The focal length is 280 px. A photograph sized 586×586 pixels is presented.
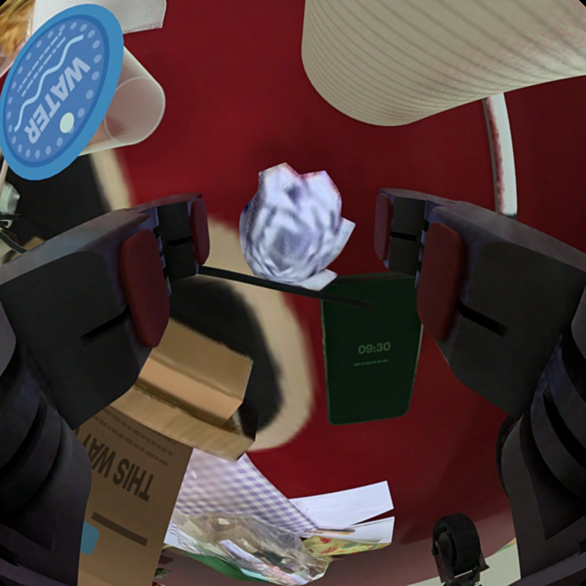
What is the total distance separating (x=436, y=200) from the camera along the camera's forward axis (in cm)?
10.3

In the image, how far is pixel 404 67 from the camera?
0.063 meters

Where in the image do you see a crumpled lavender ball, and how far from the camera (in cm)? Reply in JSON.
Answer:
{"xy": [276, 225], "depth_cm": 15.2}

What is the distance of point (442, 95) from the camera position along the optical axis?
7.4cm

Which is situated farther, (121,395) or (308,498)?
(308,498)

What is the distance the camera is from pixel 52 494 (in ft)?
0.093

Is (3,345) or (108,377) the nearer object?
(3,345)

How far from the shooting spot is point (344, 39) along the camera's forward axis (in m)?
0.066

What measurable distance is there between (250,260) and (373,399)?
0.159 meters

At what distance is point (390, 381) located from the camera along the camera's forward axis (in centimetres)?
22.0

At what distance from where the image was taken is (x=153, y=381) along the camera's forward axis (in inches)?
6.86

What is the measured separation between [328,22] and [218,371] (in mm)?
197

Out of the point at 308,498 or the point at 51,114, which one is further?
the point at 308,498

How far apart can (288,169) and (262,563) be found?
499mm

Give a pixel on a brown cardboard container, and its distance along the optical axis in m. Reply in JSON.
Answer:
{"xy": [231, 448], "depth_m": 0.205}

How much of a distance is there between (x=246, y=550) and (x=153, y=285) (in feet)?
1.378

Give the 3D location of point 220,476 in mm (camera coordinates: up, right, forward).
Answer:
(-223, -89, 286)

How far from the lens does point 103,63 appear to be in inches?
2.43

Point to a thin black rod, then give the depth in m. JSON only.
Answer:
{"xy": [225, 274], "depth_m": 0.146}

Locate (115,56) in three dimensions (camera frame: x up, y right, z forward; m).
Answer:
(0.085, -0.064, 0.061)
